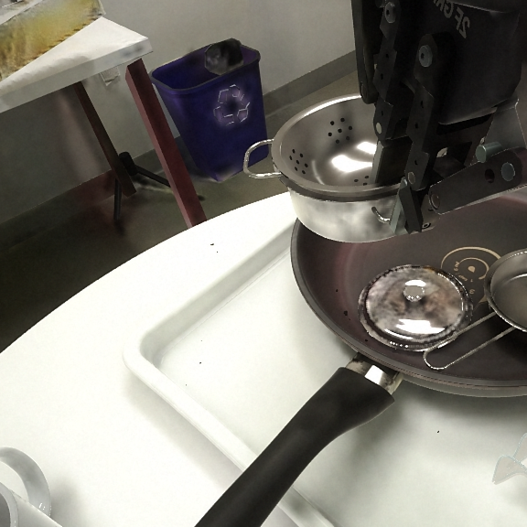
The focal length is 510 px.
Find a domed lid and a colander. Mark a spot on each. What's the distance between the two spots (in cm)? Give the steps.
Domed lid: at (416, 321), depth ≈ 41.1 cm
Colander: at (312, 149), depth ≈ 31.5 cm
Difference in the image plane ≈ 14.2 cm
Depth difference = 41.1 − 31.5 = 9.6 cm
Straight-line distance = √(difference in the image plane² + depth difference²) = √(14.2² + 9.6²) = 17.1 cm
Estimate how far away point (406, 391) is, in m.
0.386
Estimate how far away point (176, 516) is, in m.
0.344
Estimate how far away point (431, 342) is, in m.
0.402
